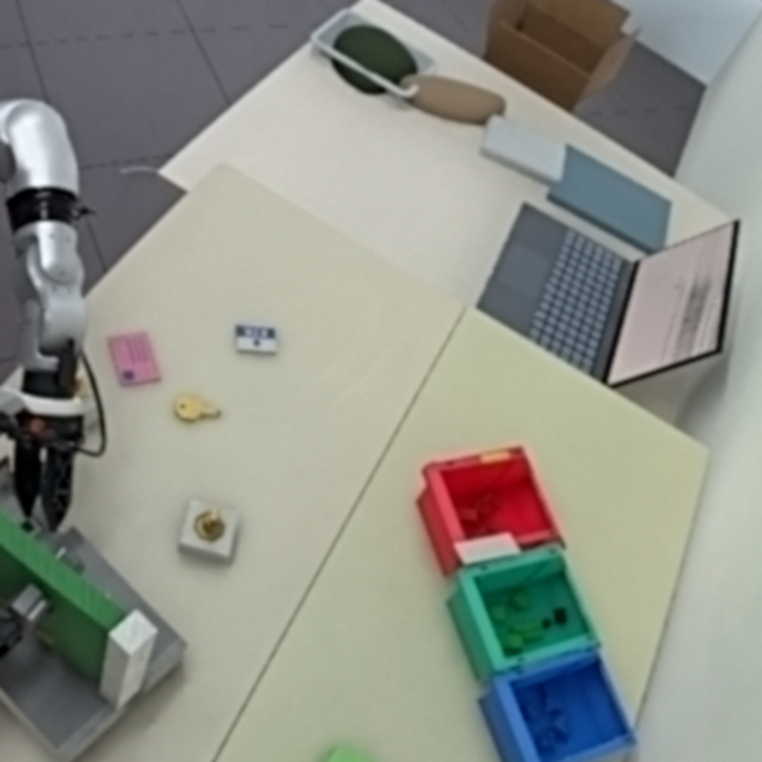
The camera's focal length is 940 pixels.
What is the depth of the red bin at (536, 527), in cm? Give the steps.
Real span ~ 14.2 cm
Opposite edges: (423, 523), (544, 494)
Span in the image = sqrt((544 - 423)**2 + (523 - 494)**2) = 124 px
Depth = focal length * real span / span in the image = 940 * 14.2 / 124 = 107.6 cm
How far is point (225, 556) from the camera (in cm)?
87.0
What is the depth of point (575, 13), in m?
2.098
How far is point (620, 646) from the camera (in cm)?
101.1
